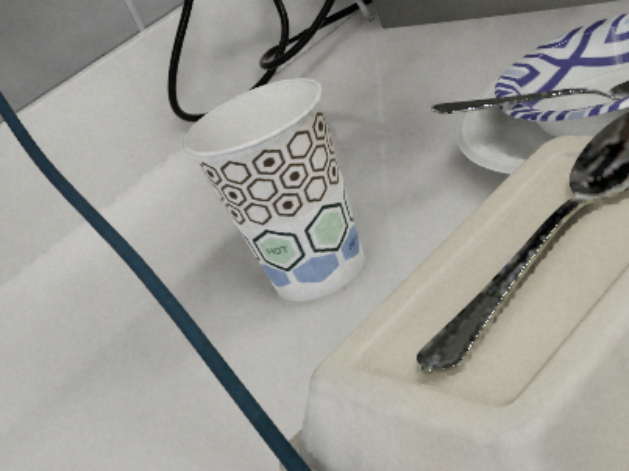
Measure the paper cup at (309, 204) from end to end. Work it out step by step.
Physical span ≈ 13.4 cm
Edge pixels: (238, 95), (356, 275)
Apparent span = sqrt((356 - 238)^2 + (275 - 95)^2) = 215 px
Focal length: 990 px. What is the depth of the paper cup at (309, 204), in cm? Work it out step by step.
Depth = focal length * physical span / apparent span = 990 * 13.4 / 215 = 61.7 cm
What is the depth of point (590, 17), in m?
0.816
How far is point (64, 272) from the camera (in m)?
0.802
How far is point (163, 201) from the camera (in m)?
0.847
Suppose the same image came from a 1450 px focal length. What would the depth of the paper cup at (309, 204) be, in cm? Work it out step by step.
Depth = focal length * physical span / apparent span = 1450 * 13.4 / 215 = 90.4 cm
